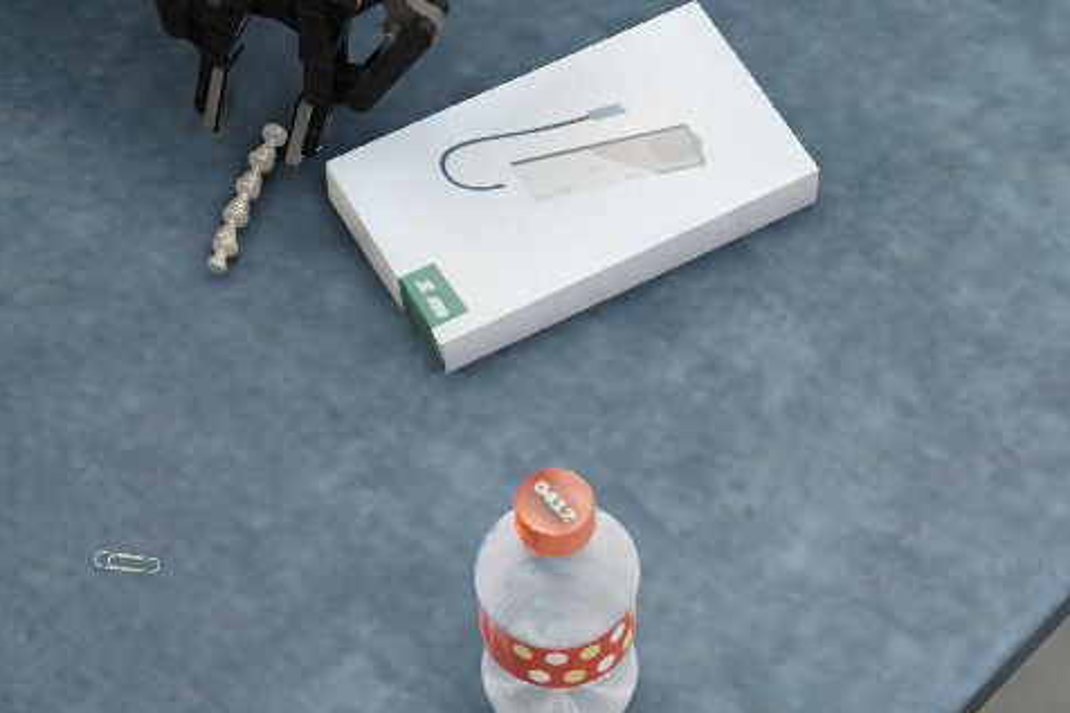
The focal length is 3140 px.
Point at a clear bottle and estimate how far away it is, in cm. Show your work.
Pixel: (558, 621)
Edge pixels: (481, 626), (636, 626)
Apparent span = 636 - 481 = 155 px
Real span ≈ 6.0 cm
Depth = focal length · real span / apparent span = 3140 · 6.0 / 155 = 121.5 cm
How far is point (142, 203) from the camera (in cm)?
139.6
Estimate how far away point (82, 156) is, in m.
1.407
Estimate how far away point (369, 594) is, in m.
1.309
